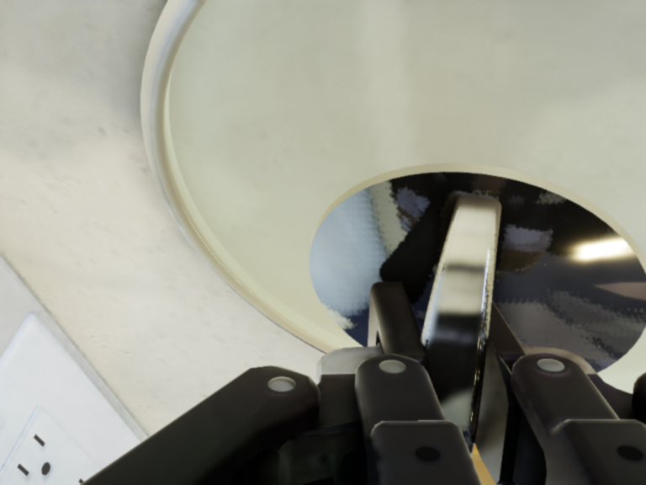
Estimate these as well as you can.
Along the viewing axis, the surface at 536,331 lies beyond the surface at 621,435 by 0.068 m.
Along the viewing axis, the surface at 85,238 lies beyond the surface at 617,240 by 0.118 m.
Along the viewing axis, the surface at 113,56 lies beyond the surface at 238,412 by 0.082 m.
